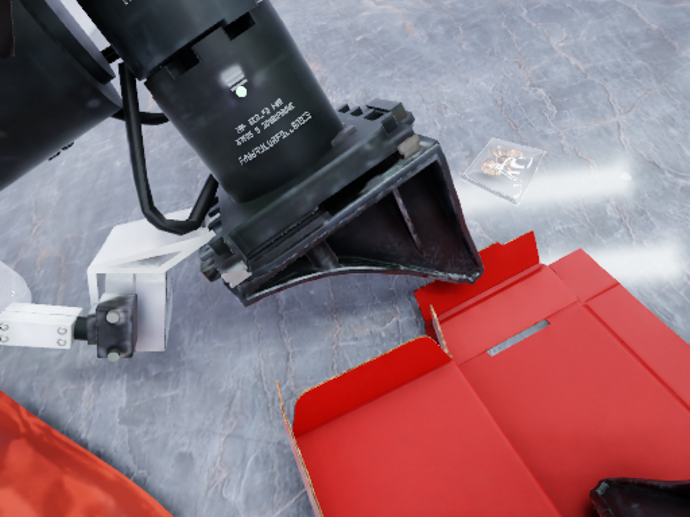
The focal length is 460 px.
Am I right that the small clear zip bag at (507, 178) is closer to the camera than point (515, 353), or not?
no
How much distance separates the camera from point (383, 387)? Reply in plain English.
Point (383, 387) has a depth from the camera of 7.8 inches.
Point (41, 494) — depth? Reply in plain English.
The camera sees point (41, 494) at a depth of 8.1 inches.
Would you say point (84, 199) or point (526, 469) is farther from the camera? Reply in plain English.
When point (84, 199) and point (526, 469) are compared by camera distance, the farther is point (84, 199).
